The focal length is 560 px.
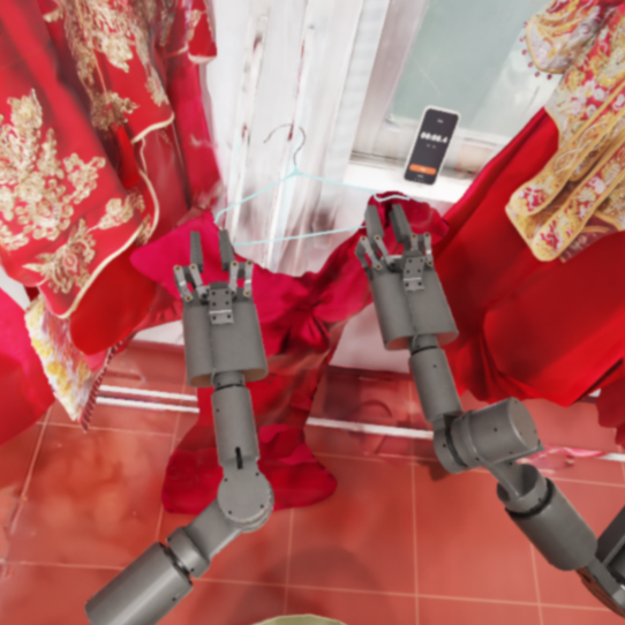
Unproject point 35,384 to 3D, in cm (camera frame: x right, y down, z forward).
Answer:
(-46.8, 12.2, 94.4)

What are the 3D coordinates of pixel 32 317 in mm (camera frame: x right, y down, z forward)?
(-392, 7, 784)

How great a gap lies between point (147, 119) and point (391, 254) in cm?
42.6

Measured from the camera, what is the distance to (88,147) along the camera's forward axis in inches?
24.16

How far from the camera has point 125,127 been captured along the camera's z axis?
727 millimetres

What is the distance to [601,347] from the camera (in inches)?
37.31

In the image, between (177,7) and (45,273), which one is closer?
(45,273)

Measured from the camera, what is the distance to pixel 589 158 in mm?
793

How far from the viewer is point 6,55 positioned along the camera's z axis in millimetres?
485

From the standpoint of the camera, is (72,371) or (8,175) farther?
(72,371)

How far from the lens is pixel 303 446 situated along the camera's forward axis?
5.961ft

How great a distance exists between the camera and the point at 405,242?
78.9cm

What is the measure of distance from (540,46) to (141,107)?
0.617 meters

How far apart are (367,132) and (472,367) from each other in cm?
55.8

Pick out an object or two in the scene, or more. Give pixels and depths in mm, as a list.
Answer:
- black phone (423,157): 1208 mm

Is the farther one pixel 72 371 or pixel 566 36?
pixel 72 371

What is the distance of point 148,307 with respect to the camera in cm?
101.3

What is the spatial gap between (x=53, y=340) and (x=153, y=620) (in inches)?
18.25
